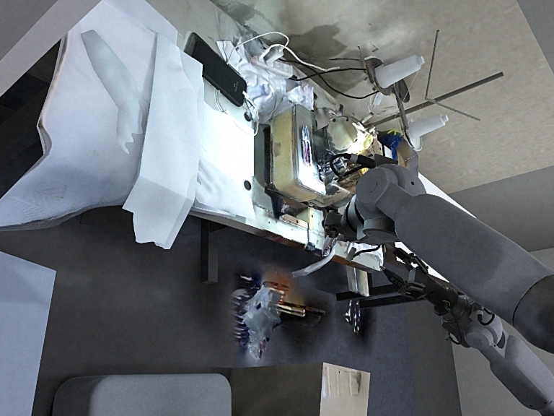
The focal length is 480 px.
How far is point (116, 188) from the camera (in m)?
0.82
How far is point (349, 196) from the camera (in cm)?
127.8
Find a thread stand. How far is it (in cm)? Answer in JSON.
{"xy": [371, 64], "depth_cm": 130.2}
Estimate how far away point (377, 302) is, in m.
2.63
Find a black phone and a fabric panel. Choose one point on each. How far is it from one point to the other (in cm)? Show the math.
Black phone: at (218, 70), depth ≈ 109.8 cm
Fabric panel: at (133, 113), depth ≈ 86.2 cm
Offset in the image plane ≈ 19.3 cm
Depth offset = 109.8 - 86.2 = 23.6 cm
Distance = √(offset in the image plane² + depth offset²) = √(19.3² + 23.6²) = 30.5 cm
